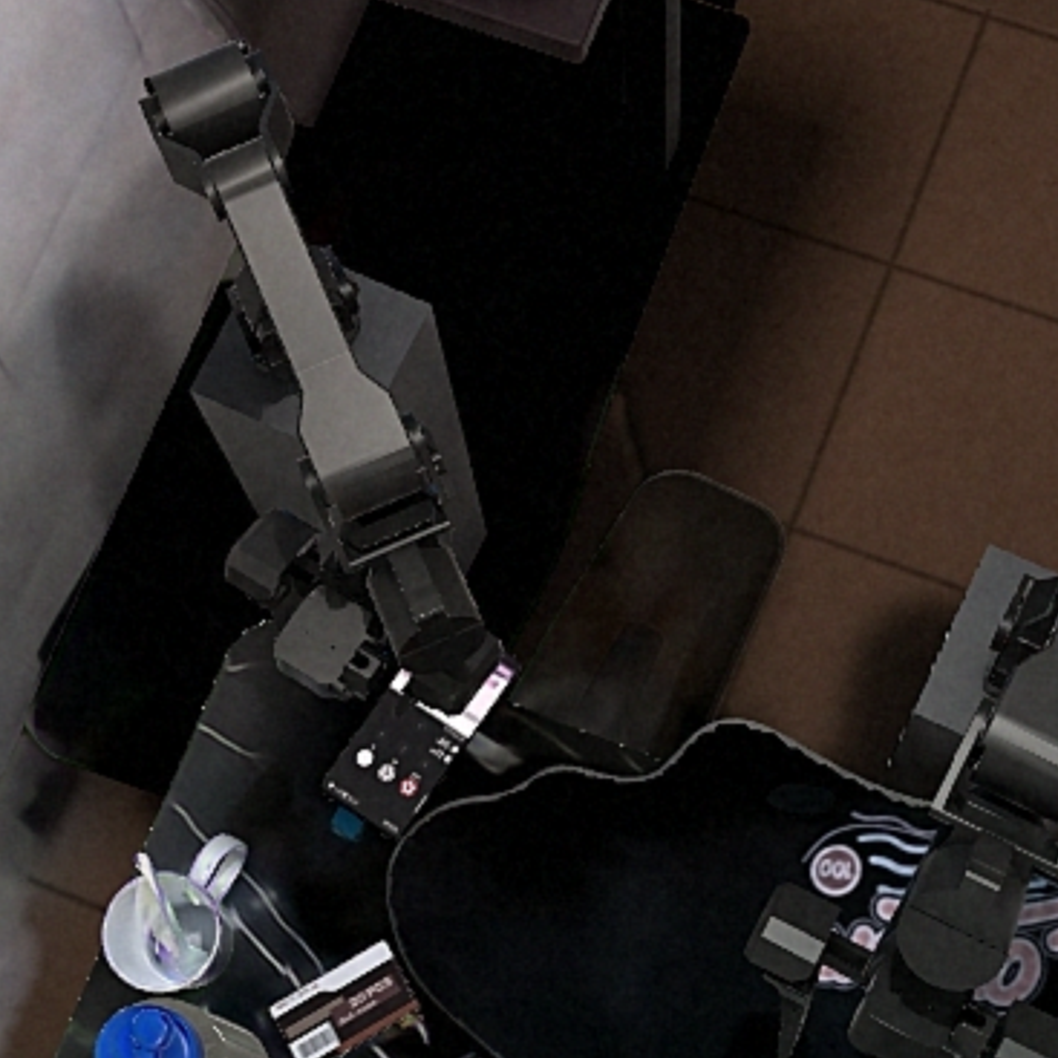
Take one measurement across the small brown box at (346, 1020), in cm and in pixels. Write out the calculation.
Actual size ~ 9.4 cm
Opposite edges: (290, 1049), (410, 989)
Size in pixels = sqrt((410 - 290)**2 + (1049 - 989)**2) = 134 px
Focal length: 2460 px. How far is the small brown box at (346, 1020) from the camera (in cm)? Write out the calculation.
Depth = focal length * actual size / size in pixels = 2460 * 9.4 / 134 = 172.6 cm
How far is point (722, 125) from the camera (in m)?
2.623
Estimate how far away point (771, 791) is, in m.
1.775
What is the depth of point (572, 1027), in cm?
171.7
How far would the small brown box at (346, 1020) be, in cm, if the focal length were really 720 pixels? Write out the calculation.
Depth = focal length * actual size / size in pixels = 720 * 9.4 / 134 = 50.5 cm
